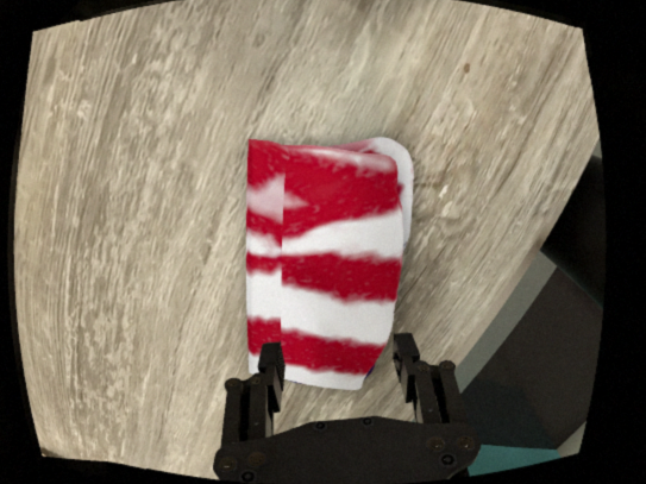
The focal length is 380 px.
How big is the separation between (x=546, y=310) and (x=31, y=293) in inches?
66.49

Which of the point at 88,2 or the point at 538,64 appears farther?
the point at 538,64

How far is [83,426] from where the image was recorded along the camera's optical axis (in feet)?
1.218

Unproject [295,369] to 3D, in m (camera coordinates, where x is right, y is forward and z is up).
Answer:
(-0.024, 0.313, -0.111)

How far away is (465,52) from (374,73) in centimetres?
6.7

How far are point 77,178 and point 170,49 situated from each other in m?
0.124

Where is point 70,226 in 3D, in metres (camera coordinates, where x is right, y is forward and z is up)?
(-0.210, 0.263, 0.013)

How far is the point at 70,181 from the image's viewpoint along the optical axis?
0.814 feet

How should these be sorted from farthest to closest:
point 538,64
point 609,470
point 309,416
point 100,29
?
1. point 309,416
2. point 538,64
3. point 100,29
4. point 609,470

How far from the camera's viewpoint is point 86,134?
0.234m

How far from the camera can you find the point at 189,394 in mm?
341

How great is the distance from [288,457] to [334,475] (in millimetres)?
17

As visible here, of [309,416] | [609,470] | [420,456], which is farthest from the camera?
[309,416]

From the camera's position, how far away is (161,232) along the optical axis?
0.883 ft

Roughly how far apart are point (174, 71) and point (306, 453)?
23.6cm

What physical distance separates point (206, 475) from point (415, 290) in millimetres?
365

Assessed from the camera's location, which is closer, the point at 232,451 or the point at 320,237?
the point at 232,451

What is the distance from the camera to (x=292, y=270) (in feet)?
0.898

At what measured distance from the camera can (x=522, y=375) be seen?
1.557 m

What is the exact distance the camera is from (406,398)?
15.1 cm

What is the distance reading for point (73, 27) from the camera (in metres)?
0.200

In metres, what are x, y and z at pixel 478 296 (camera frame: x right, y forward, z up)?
(0.135, 0.303, -0.047)

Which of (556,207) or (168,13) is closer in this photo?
(168,13)
